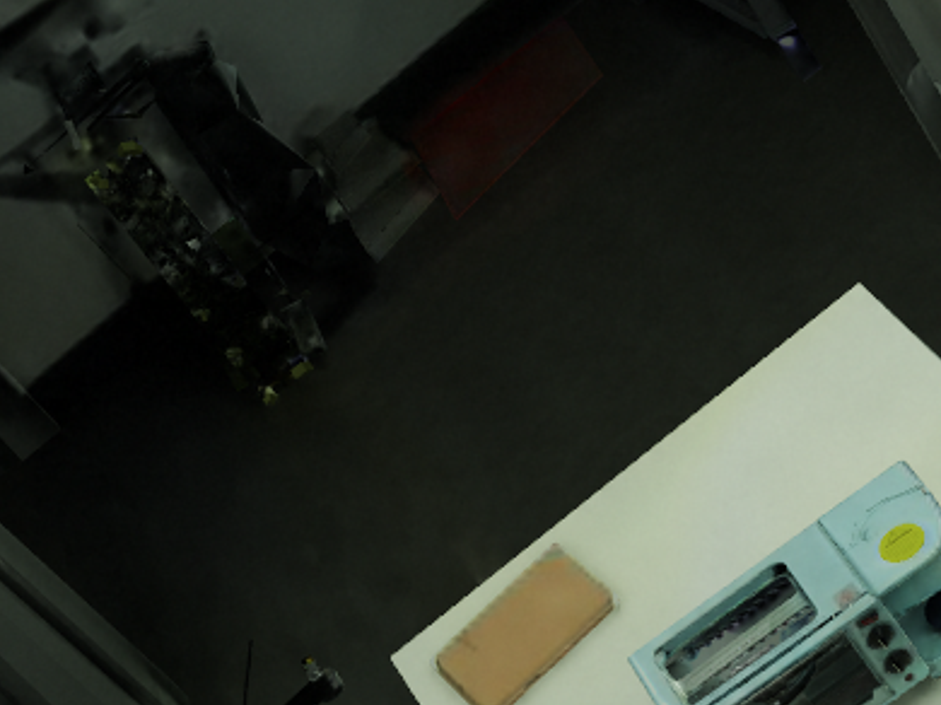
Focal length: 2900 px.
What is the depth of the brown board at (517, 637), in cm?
430.2
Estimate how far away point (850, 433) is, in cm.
421.1
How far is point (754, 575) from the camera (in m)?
3.828
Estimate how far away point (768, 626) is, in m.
3.789
